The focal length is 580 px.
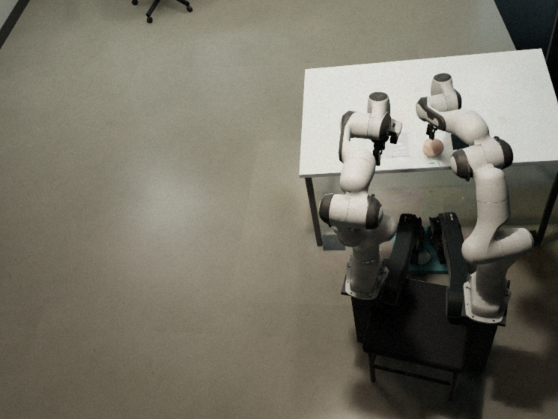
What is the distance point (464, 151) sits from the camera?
6.864 ft

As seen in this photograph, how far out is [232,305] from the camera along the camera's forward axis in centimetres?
334.2

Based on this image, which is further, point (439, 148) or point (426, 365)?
point (439, 148)

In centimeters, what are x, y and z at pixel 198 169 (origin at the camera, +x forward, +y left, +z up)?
(402.0, 55.1, 27.8)

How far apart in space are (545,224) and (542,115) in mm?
605

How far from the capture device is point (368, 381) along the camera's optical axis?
2950mm

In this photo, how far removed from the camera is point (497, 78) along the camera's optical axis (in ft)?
9.932

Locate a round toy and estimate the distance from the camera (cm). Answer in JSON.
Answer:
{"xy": [435, 145], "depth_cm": 273.0}

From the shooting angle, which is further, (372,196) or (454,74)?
(454,74)

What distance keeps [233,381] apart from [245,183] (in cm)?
134.2

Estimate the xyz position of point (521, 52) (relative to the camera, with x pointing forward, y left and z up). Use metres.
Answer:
(3.109, -1.292, 0.833)

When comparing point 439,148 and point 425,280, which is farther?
point 425,280

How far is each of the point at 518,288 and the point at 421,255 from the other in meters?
0.535

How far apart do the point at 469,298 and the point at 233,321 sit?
139.2 centimetres

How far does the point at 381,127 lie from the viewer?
214.7 cm

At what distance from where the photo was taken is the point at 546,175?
3.511m

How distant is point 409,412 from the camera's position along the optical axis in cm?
282.8

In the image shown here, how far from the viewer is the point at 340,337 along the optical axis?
3.117m
